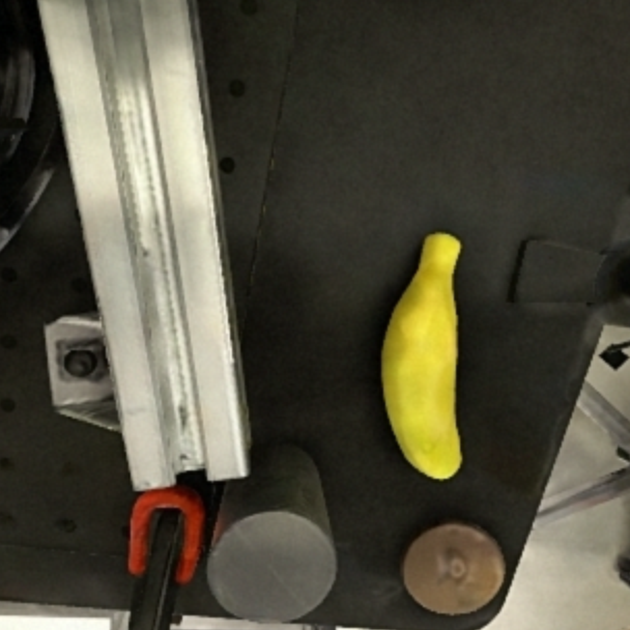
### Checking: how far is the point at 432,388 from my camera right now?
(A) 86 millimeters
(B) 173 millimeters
B

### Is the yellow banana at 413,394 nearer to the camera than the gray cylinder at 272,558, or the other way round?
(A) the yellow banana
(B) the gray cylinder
B

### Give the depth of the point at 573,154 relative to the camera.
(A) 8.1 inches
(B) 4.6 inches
A

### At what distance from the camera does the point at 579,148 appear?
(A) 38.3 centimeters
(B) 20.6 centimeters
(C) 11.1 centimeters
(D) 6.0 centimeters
B

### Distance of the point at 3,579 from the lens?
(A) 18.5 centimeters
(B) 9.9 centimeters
A

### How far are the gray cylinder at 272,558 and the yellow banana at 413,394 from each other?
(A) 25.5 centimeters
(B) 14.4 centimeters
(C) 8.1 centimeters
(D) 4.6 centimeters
C

